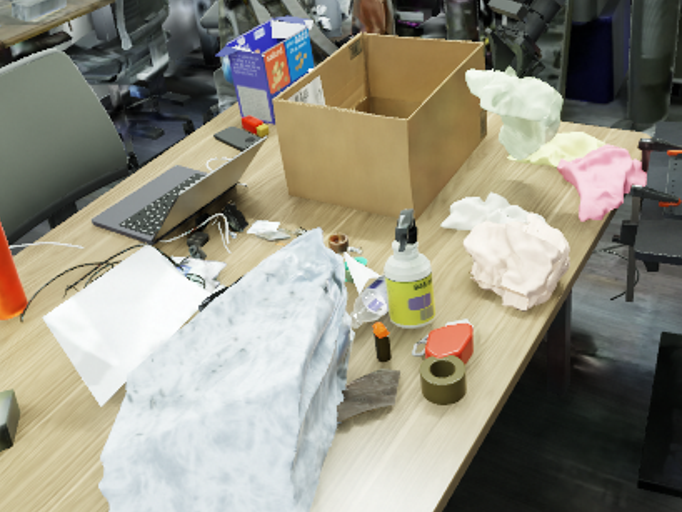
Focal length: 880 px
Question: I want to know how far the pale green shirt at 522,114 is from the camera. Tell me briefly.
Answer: Maybe 6.0 ft.

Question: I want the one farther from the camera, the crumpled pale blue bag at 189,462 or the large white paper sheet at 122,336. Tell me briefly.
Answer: The large white paper sheet, by depth.

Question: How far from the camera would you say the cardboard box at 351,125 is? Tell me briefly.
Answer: About 6.5 ft.

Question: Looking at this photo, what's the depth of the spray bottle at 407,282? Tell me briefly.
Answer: Looks like 5.4 ft.

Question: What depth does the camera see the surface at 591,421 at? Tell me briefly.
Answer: It's 7.9 ft away.

